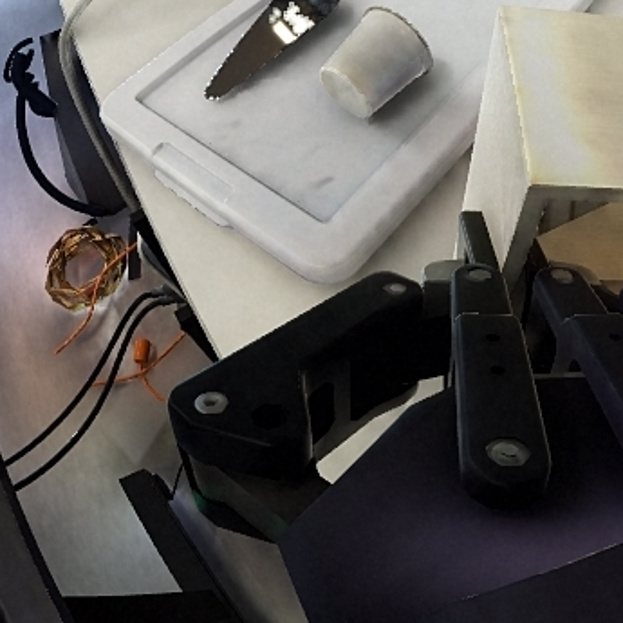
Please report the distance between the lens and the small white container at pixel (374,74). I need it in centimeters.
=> 27.8 cm.
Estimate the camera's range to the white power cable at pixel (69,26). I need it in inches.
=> 15.7 in.
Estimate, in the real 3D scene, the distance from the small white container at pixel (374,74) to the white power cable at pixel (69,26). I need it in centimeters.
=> 27.1 cm.
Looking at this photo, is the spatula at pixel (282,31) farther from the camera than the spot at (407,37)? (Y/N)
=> Y.
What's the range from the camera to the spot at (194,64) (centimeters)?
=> 35.3 cm.
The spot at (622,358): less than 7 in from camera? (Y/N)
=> Y.
